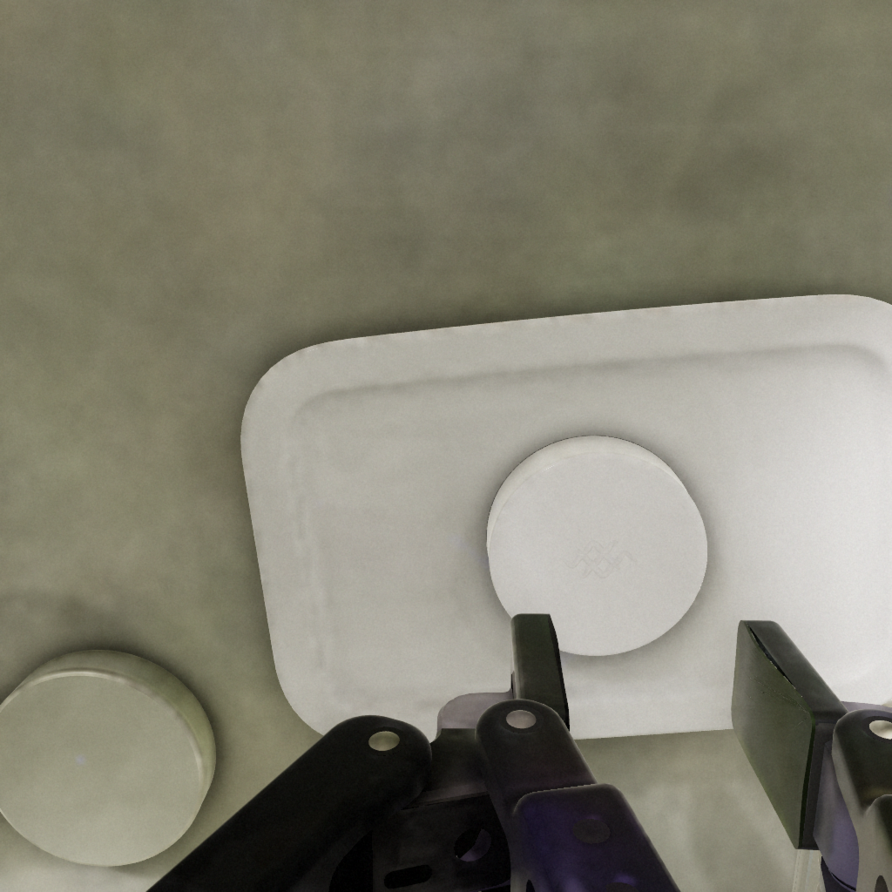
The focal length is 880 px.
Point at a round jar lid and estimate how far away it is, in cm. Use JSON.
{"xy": [133, 767], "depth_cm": 25.0}
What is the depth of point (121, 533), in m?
0.25
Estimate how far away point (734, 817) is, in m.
0.26
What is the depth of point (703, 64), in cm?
21.4
